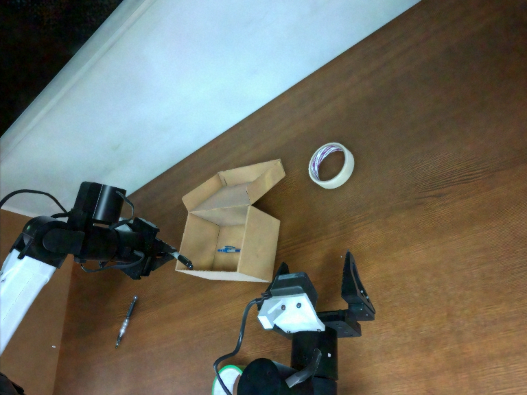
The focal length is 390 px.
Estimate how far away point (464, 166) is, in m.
0.63
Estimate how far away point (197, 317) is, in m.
0.90
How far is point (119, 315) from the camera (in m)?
1.11
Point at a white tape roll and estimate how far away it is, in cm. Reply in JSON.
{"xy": [314, 161], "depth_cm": 81.0}
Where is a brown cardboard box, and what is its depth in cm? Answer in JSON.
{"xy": [218, 199], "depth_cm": 90.0}
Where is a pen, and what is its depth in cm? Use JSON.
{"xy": [123, 330], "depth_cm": 106.1}
